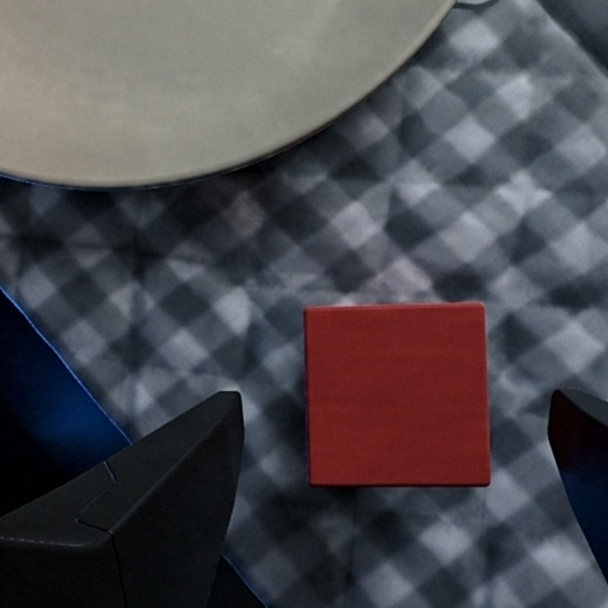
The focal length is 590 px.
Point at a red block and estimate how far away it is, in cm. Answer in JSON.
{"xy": [408, 415], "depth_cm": 10.3}
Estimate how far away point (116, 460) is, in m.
0.080
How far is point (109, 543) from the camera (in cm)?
6.1
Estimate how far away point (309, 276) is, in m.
0.163
